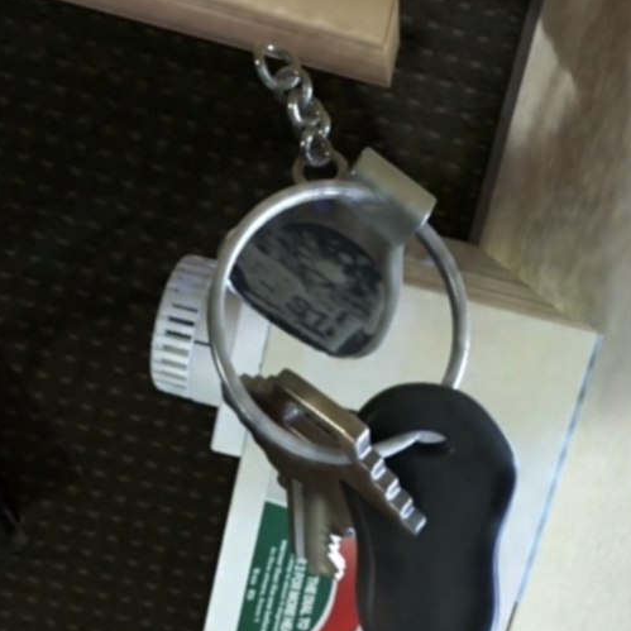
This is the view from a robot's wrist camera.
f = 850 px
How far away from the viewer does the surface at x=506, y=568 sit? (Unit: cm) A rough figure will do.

33

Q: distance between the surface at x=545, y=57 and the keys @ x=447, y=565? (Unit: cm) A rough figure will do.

63

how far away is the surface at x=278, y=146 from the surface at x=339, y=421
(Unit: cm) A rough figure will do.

84

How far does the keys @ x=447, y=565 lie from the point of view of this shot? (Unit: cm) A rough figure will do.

9

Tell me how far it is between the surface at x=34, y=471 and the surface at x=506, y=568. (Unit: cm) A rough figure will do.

77

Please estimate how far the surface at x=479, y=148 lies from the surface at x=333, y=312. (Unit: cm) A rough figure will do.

80

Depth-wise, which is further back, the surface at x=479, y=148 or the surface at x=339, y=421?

surface at x=479, y=148

